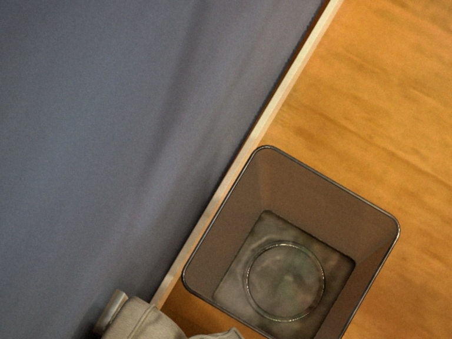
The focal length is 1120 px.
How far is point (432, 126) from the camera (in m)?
2.148
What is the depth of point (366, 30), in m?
2.194
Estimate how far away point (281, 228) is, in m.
2.100
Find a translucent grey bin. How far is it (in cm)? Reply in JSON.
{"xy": [286, 219], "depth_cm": 209.0}
